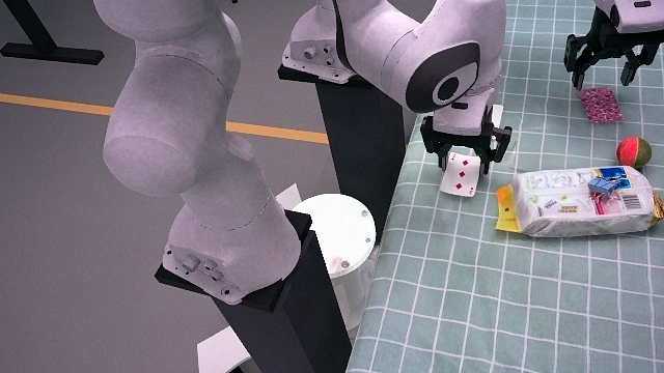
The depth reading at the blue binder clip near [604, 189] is 784 millimetres.
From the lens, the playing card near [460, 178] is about 910 millimetres away.
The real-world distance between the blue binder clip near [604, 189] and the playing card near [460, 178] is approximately 216 millimetres.
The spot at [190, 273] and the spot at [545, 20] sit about 866 millimetres from each other.
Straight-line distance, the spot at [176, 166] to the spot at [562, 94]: 755 millimetres.
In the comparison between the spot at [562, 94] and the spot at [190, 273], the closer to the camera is the spot at [190, 273].
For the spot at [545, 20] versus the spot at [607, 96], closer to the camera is the spot at [607, 96].
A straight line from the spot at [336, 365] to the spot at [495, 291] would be 495 millimetres long.
